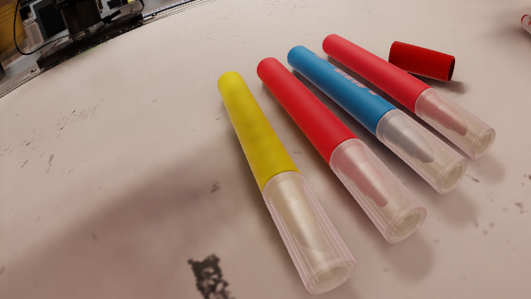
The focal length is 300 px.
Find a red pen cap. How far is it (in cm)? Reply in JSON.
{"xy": [407, 56], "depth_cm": 16.2}
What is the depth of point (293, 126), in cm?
14.2
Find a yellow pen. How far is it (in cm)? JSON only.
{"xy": [267, 146], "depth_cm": 10.7}
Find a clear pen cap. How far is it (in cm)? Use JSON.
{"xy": [419, 140], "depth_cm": 9.9}
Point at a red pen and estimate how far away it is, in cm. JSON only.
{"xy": [326, 124], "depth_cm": 11.3}
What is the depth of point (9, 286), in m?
0.079
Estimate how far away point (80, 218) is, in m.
0.110
